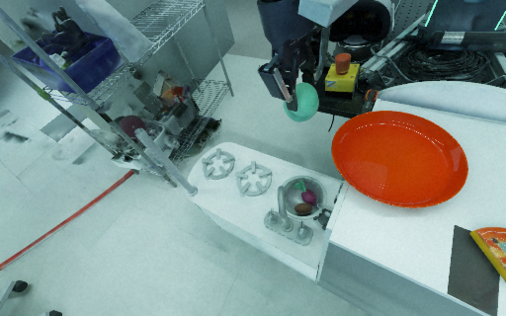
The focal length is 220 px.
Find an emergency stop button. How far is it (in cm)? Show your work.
Pixel: (338, 86)
Opposite edges: (338, 97), (344, 53)
Size in pixels = √((344 − 338)² + (97 − 53)²) = 44 px
True size ≈ 11.0 cm
Distance from the camera = focal length × true size ÷ size in pixels = 220 × 11.0 ÷ 44 = 55.0 cm
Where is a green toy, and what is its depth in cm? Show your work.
Pixel: (308, 97)
Opposite edges: (291, 118), (314, 88)
Size in pixels = √((314 − 291)² + (118 − 88)²) = 38 px
True size ≈ 6.4 cm
Distance from the camera = focal length × true size ÷ size in pixels = 220 × 6.4 ÷ 38 = 37.1 cm
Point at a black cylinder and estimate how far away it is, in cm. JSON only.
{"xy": [461, 39], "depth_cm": 53.4}
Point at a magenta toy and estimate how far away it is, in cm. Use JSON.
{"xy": [311, 197], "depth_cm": 74.6}
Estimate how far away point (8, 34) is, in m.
0.934
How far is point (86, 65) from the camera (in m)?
0.828
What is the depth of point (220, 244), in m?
1.160
